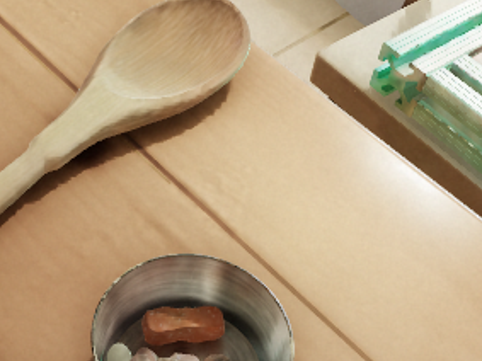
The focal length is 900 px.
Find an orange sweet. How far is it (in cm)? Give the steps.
Pixel: (174, 319)
Edges: (143, 327), (222, 320)
Span in pixels = √((222 - 143)² + (327 - 320)²) = 79 px
Physical span ≈ 2.6 cm
Distance from the camera = focal length · physical span / span in pixels = 900 · 2.6 / 79 = 29.6 cm
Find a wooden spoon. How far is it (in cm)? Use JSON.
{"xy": [196, 38], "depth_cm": 39.2}
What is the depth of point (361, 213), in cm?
34.5
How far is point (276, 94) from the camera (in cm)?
38.4
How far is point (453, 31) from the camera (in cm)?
59.2
